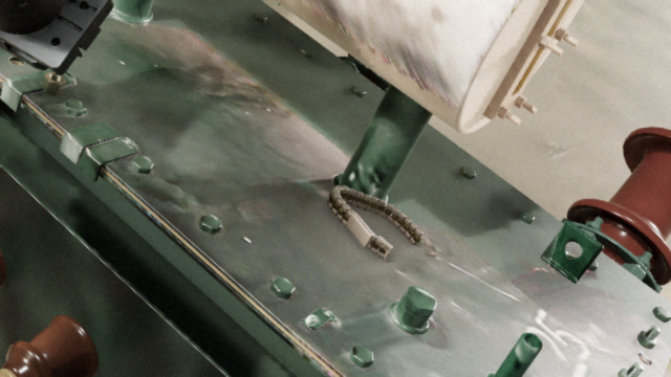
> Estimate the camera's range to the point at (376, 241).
Around 27.1 inches.
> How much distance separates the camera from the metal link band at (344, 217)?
Around 27.8 inches.
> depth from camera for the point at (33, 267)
Around 26.8 inches.
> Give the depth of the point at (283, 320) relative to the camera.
Around 23.1 inches.
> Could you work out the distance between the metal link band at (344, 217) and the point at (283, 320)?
Around 5.7 inches.
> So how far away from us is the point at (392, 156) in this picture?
Around 28.4 inches.
